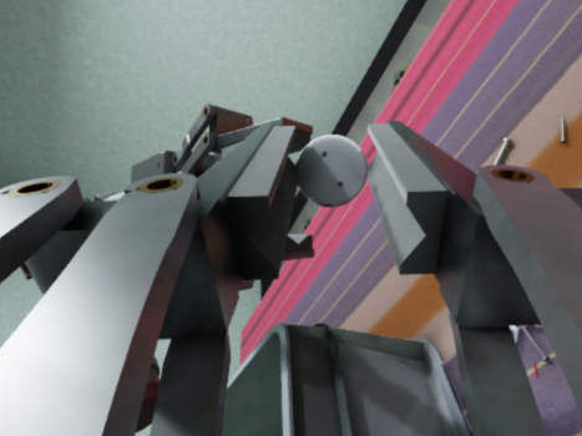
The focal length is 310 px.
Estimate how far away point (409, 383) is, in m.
0.288
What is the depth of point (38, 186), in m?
0.048
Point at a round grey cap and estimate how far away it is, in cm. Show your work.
Pixel: (342, 178)
Edges: (331, 134), (331, 208)
Apparent span = 208 - 134 = 74 px
Actual span ≈ 2.7 cm
Depth = focal length × actual span / apparent span = 310 × 2.7 / 74 = 11.3 cm
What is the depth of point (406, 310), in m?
0.371
